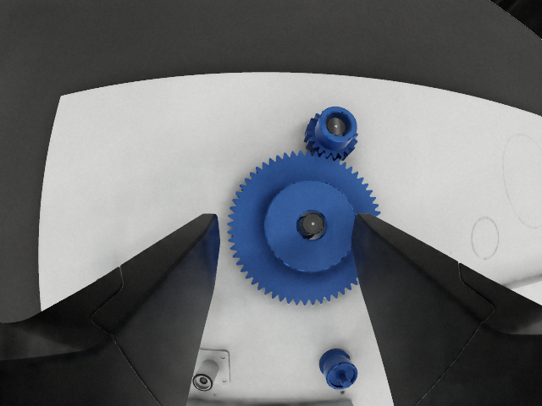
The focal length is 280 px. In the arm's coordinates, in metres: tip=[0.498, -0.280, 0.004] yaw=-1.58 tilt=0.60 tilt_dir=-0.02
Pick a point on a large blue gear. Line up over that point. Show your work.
Large blue gear: at (273, 238)
Where the gripper would land: (283, 232)
Error right in the picture ≈ -0.003 m
Error up in the picture ≈ -0.002 m
Picture right, in the arm's axes = (cos(yaw), sin(yaw)) = (cos(-1.58), sin(-1.58)) = (-0.009, -1.000)
Picture up, in the arm's axes = (-sin(yaw), cos(yaw)) = (1.000, -0.009)
Move = error right · picture right + error up · picture up = -0.003 · (-0.009, -1.000) + (-0.002) · (1.000, -0.009) = (-0.002, 0.003) m
Goal = tip + move = (0.498, -0.280) + (-0.002, 0.003) = (0.496, -0.277) m
Length of the move = √((-0.002)² + 0.003²) = 0.004 m
Lined up already (within 0.02 m)? 0.004 < 0.02, so yes
